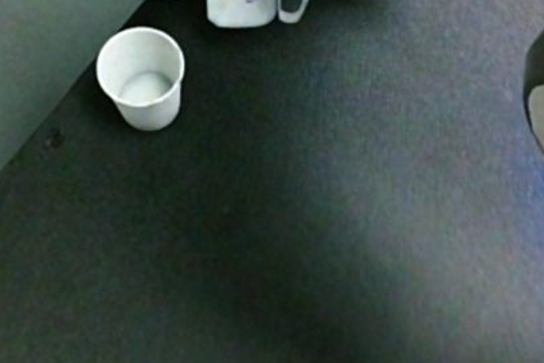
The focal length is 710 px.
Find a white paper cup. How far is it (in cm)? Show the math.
Position in the image: (134, 88)
Endpoints: (113, 100), (181, 51)
Apparent size = √((181 - 113)² + (100 - 51)²) = 84 px
True size ≈ 8.1 cm
Distance from the camera = focal length × true size / apparent size = 710 × 8.1 / 84 = 68.5 cm
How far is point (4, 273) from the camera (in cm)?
69.1
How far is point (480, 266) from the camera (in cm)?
71.0
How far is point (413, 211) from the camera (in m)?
0.728
